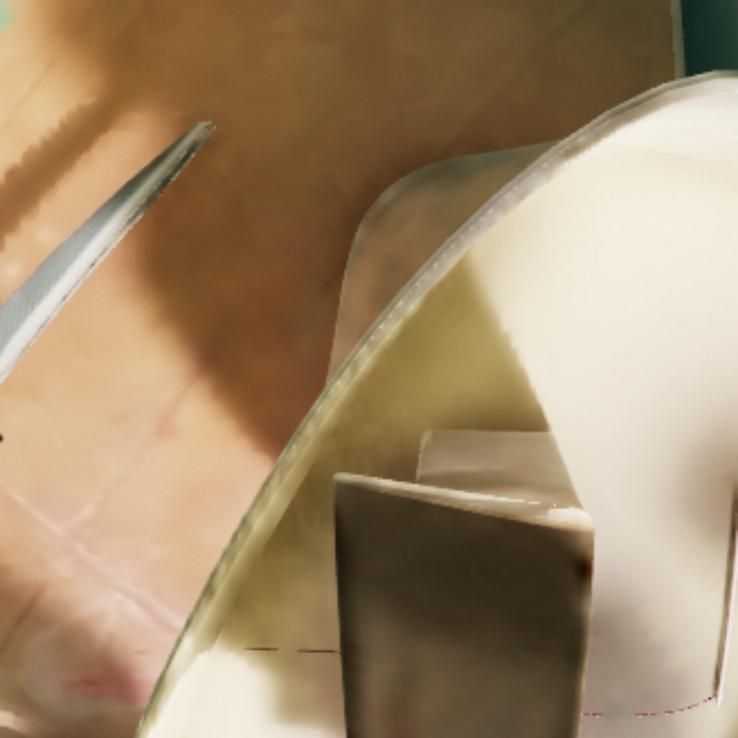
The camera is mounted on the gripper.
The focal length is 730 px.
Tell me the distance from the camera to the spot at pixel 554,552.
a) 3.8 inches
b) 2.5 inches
b)
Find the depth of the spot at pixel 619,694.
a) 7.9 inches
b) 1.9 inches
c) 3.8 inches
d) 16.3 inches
c)
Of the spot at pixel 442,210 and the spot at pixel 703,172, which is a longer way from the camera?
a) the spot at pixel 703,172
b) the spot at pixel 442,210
b)
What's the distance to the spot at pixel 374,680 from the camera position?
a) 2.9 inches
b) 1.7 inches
a)
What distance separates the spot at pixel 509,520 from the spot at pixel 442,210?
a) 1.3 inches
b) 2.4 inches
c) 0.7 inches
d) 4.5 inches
d)
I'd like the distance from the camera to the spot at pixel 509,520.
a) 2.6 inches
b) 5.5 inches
a)
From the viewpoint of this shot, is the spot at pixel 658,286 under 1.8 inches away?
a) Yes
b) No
b)
